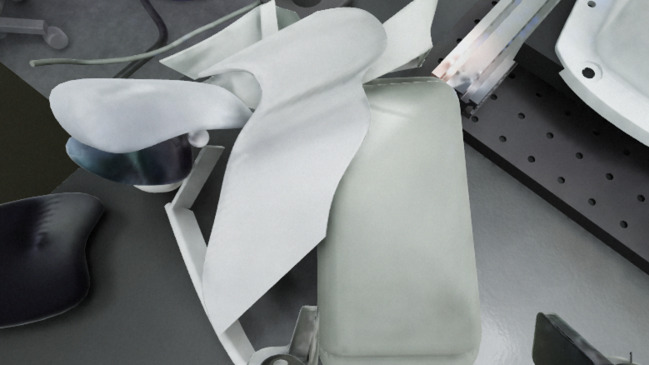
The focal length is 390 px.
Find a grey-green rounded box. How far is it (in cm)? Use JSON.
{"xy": [390, 180], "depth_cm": 20.0}
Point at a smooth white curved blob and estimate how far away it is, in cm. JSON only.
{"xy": [111, 131], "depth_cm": 15.6}
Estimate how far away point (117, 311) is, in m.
0.26
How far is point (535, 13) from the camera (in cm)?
29.6
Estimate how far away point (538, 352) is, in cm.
15.0
